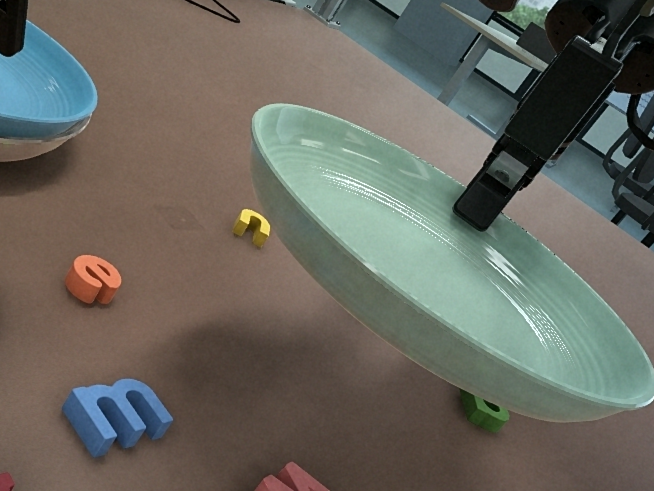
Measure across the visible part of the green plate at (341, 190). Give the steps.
Actual size ≈ 16.4 cm
Edges: (251, 141), (632, 409)
Size in the image = √((632 - 251)² + (409 - 141)²) = 466 px
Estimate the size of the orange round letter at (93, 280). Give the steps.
Actual size ≈ 2.4 cm
Edges: (70, 269), (115, 291)
Size in the image = √((115 - 70)² + (291 - 269)²) = 50 px
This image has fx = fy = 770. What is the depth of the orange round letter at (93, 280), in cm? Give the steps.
Depth = focal length · actual size / size in the image = 770 · 2.4 / 50 = 37.0 cm
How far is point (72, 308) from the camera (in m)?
0.354
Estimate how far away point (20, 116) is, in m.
0.386
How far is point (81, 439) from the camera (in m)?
0.290
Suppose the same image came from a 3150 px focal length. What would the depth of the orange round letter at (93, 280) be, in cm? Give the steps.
Depth = focal length · actual size / size in the image = 3150 · 2.4 / 50 = 151.2 cm
